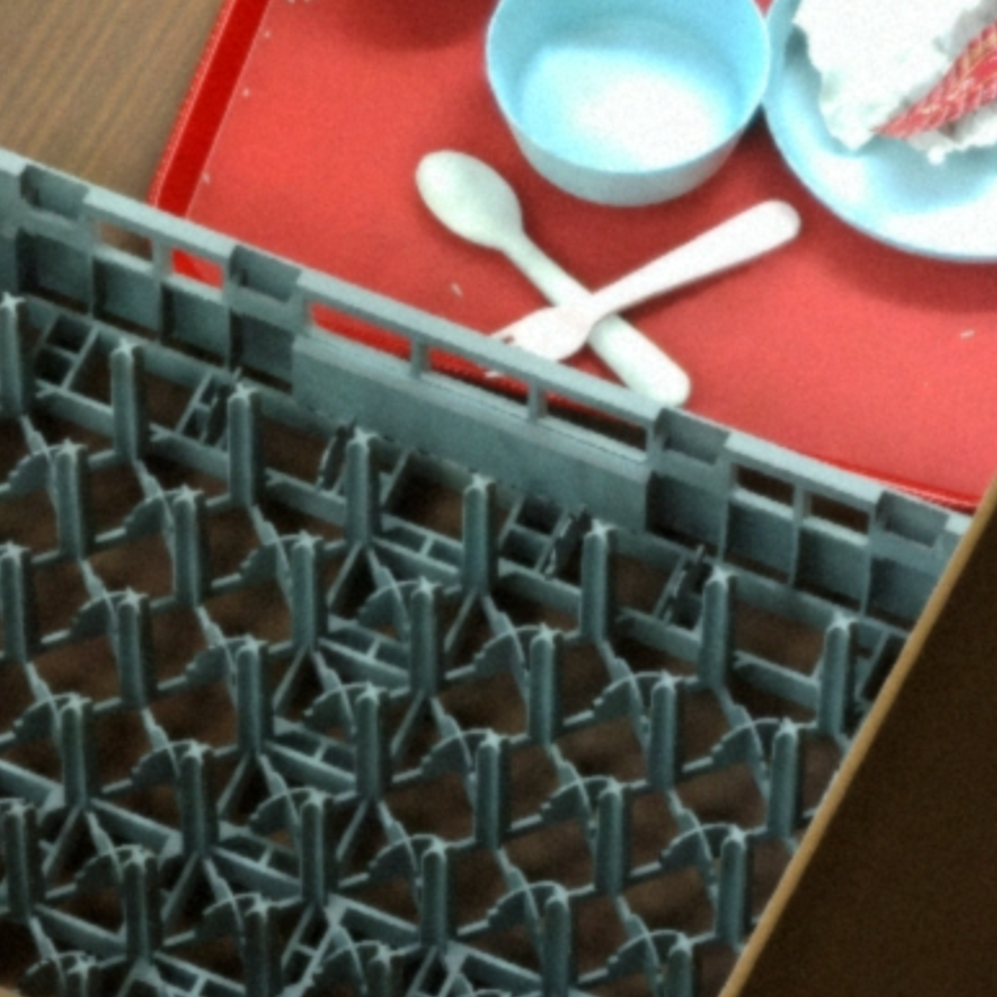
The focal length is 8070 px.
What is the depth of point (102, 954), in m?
3.232
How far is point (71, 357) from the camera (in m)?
3.356
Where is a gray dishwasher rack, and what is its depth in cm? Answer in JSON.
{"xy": [559, 479], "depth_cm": 330.2}
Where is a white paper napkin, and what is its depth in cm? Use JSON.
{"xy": [874, 65], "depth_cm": 341.4}
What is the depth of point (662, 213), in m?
3.408
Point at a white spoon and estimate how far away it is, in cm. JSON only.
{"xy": [468, 215], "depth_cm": 340.4}
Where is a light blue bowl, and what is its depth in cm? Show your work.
Pixel: (587, 104)
Edge pixels: (499, 5), (746, 129)
Size in pixels = √((746 − 499)² + (129 − 5)²) = 276 px
Physical size ≈ 12.2 cm
Depth = focal length × physical size ÷ size in pixels = 8070 × 12.2 ÷ 276 = 356.7 cm
